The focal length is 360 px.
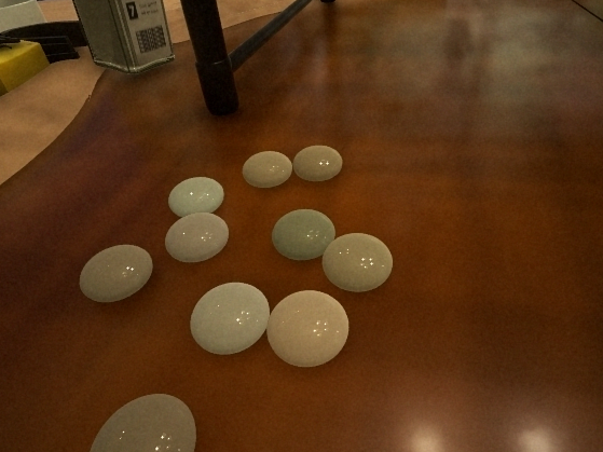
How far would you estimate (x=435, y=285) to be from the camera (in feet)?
0.307

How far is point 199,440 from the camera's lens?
72 mm

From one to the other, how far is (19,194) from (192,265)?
92mm

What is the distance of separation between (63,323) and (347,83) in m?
0.178

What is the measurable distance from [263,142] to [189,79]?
0.111 metres

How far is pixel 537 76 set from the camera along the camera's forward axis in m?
0.192

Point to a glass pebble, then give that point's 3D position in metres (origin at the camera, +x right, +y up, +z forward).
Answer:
(368,259), at (0.017, -0.008, 0.091)

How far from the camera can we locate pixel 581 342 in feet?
0.255

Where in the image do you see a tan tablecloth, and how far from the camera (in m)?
(40, 109), 0.201 m

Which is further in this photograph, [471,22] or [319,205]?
[471,22]

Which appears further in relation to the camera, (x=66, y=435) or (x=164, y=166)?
(x=164, y=166)

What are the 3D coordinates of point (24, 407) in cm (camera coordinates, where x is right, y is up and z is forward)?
(-6.0, -3.9, 8.1)

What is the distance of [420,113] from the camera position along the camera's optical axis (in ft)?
0.558

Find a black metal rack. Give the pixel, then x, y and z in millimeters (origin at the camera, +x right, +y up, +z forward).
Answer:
(216, 86), at (-41, 67, 177)

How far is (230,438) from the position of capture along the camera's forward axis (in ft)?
0.234

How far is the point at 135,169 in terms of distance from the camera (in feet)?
0.508

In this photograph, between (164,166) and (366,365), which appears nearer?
(366,365)

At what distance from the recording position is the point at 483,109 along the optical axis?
0.168m

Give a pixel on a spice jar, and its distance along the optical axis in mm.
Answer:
(129, 30), 232 mm

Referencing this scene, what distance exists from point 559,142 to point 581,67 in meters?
0.095

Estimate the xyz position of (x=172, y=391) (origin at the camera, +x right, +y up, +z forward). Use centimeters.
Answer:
(-2.8, -3.6, 8.0)
